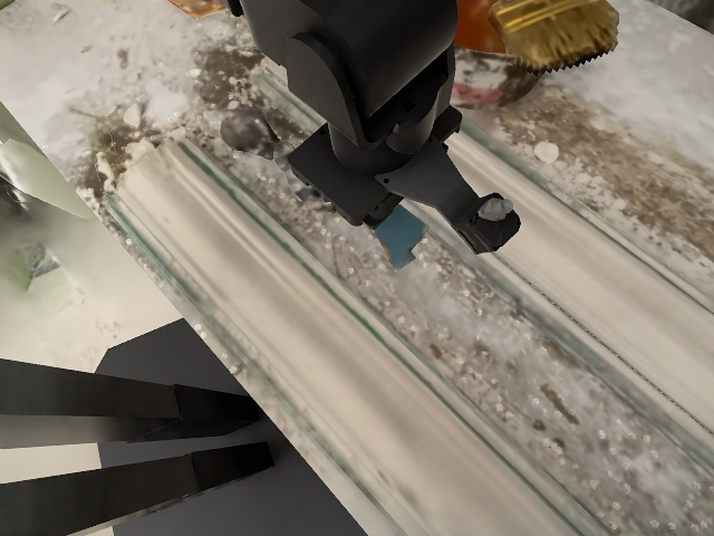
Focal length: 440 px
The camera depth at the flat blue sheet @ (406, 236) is 368mm.
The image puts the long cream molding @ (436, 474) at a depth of 342mm.
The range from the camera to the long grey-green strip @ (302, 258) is 409mm.
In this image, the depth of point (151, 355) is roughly 989mm.
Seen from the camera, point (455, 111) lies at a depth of 288mm.
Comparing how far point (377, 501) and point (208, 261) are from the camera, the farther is point (208, 261).
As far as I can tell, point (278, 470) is 887mm from the camera.
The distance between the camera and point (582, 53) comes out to 380mm.
